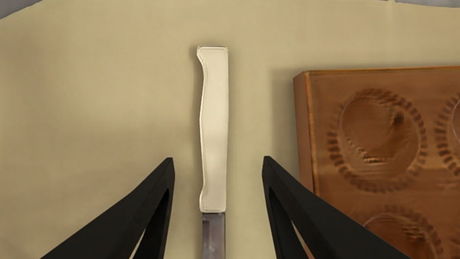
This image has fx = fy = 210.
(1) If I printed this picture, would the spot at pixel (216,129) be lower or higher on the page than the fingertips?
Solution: Higher.
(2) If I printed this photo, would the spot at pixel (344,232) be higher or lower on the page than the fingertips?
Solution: Lower.
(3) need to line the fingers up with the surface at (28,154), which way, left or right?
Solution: Left.
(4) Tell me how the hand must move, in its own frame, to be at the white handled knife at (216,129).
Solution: 0.0 inches left / 0.2 inches up / 1.0 inches forward.
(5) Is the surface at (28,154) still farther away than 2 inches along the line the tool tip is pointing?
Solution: No.
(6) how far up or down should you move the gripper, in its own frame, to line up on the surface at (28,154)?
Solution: 0.5 inches down.
